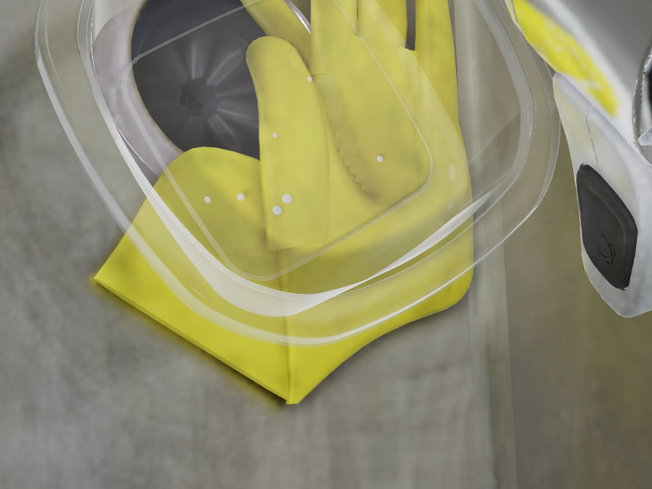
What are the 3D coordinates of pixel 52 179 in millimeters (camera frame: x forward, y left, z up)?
(373, 98, 23)

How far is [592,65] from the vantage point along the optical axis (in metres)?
0.207

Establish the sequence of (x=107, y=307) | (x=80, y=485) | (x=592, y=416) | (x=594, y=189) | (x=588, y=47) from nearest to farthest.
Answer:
1. (x=588, y=47)
2. (x=594, y=189)
3. (x=80, y=485)
4. (x=107, y=307)
5. (x=592, y=416)

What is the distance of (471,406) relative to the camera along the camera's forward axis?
43.6cm

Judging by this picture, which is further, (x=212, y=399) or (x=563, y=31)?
(x=212, y=399)

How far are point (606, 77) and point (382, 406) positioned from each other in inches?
9.49

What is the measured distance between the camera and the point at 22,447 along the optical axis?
34.3 cm

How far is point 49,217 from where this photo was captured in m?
0.369

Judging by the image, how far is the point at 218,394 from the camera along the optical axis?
386mm

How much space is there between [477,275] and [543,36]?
0.238 metres

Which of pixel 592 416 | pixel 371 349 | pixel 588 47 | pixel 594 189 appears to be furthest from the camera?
pixel 371 349

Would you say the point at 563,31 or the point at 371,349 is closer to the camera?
the point at 563,31

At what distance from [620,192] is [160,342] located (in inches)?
7.91

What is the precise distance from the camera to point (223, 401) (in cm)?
38.6

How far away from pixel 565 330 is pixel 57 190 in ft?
0.672

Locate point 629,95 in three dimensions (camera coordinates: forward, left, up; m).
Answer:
(0.198, -0.059, 0.029)

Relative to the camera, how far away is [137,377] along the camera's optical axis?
371 millimetres

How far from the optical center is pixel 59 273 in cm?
36.6

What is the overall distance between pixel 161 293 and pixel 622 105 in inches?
8.56

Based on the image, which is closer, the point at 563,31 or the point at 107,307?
the point at 563,31

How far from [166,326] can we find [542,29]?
20.5 centimetres

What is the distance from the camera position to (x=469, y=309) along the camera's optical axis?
0.448 meters

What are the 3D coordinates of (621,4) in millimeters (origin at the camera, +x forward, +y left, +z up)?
(193, -55, 45)
